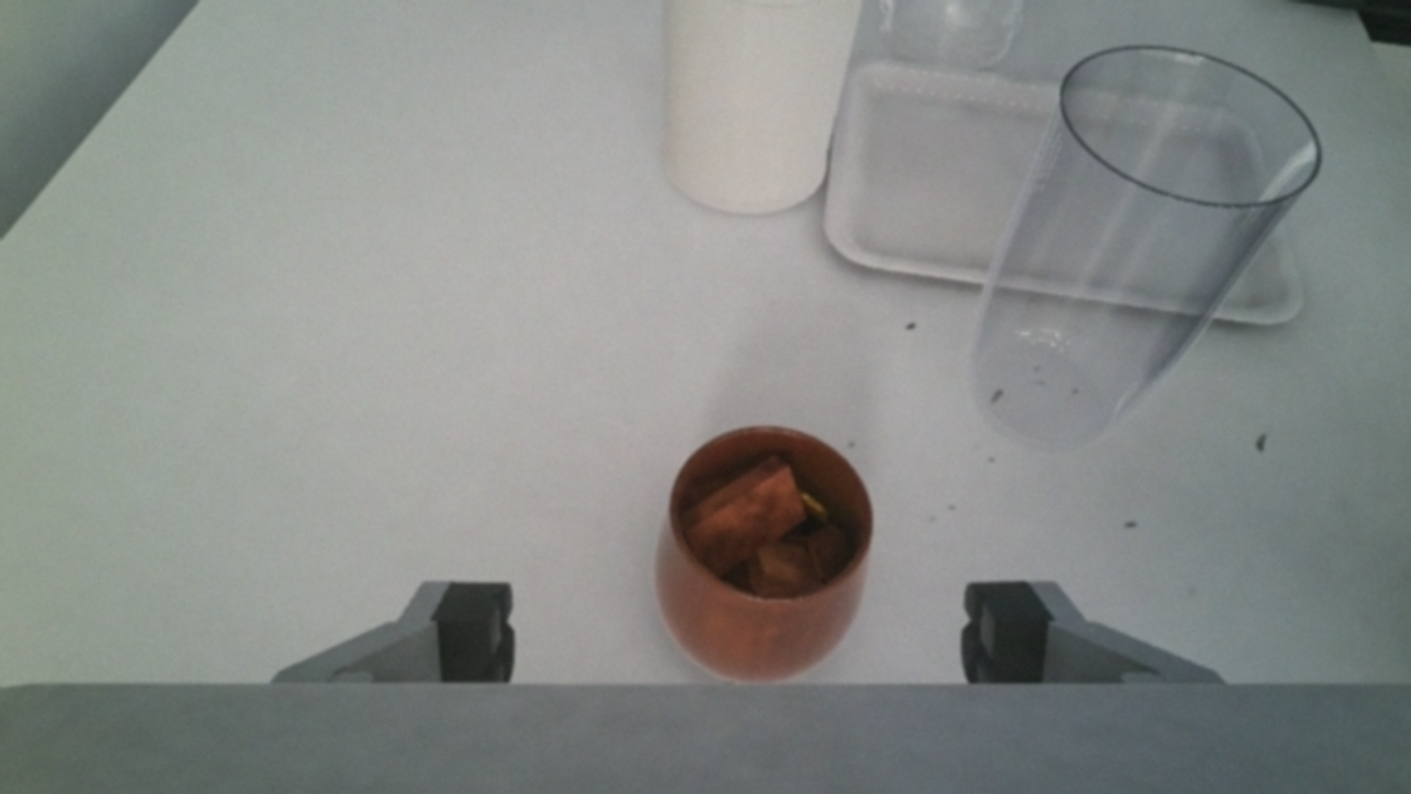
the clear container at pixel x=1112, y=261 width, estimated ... 0.083 metres
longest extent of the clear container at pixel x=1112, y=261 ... 0.163 metres
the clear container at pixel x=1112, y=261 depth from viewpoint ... 0.330 metres
